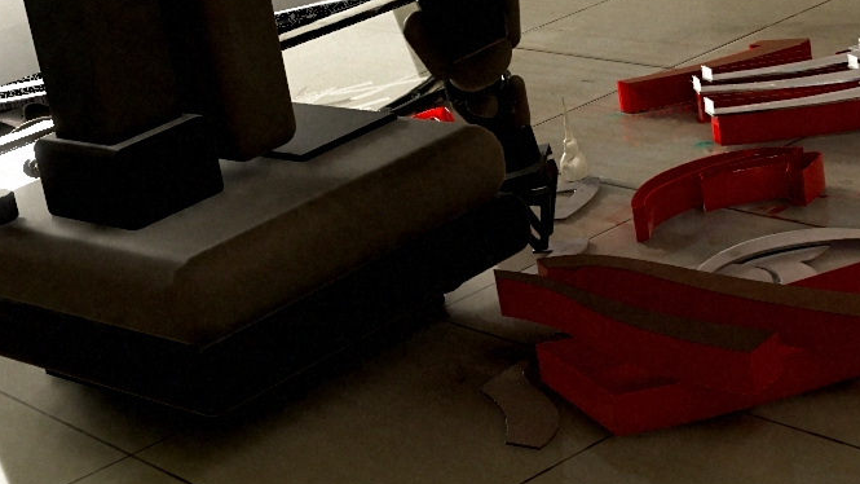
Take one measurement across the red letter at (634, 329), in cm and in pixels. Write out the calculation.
True size: about 5.4 cm
Edge pixels: (627, 363), (640, 308)
Size in pixels = sqrt((640 - 627)^2 + (363 - 308)^2) = 57 px
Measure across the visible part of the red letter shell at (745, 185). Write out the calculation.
True size: about 14.4 cm
Edge pixels: (701, 190), (824, 177)
Size in pixels = sqrt((824 - 701)^2 + (190 - 177)^2) = 124 px
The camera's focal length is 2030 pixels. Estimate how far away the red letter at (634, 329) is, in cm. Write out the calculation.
Depth = focal length * true size / size in pixels = 2030 * 5.4 / 57 = 192.3 cm
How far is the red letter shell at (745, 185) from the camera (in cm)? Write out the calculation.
Depth = focal length * true size / size in pixels = 2030 * 14.4 / 124 = 235.7 cm
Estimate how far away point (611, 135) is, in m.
2.724
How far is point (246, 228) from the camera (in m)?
2.013
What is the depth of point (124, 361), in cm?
203.3
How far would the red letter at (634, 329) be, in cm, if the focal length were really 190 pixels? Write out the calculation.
Depth = focal length * true size / size in pixels = 190 * 5.4 / 57 = 18.0 cm
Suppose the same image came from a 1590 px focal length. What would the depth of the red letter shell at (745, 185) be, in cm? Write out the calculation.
Depth = focal length * true size / size in pixels = 1590 * 14.4 / 124 = 184.6 cm
